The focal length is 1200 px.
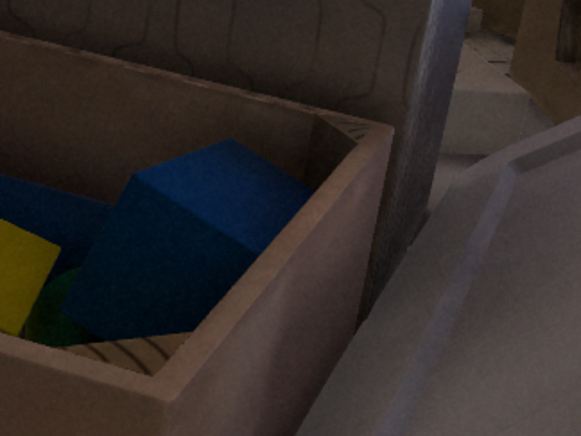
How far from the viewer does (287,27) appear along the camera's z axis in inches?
10.56

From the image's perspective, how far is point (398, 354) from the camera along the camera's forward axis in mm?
251

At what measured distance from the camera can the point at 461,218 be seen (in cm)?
33.7

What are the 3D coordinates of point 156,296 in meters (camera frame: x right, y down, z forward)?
(-0.023, 0.013, 0.205)

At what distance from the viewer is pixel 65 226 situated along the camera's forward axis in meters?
0.262

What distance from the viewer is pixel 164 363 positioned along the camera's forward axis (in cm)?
15.3

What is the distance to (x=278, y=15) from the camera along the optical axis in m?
0.268

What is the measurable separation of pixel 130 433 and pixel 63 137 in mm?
145

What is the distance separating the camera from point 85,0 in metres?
0.279

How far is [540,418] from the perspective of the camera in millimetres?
200

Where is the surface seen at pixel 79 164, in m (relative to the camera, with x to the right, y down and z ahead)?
(-0.049, -0.013, 0.282)

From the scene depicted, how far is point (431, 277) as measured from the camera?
29.5cm

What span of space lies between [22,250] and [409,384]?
0.261 feet

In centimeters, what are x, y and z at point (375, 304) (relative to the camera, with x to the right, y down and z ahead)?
(2.1, 2.1, 29.7)
